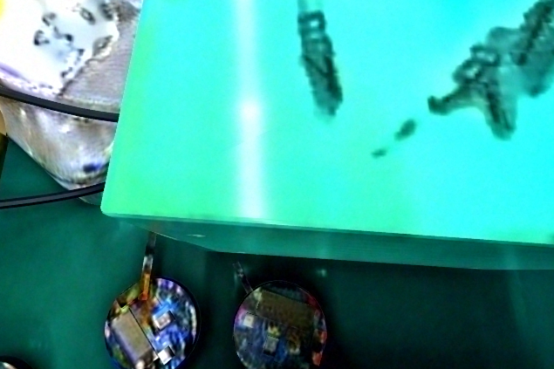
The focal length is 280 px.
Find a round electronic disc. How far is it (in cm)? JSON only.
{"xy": [289, 330], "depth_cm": 13.5}
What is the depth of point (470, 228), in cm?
5.8
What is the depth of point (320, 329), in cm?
13.5
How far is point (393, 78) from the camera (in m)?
0.07
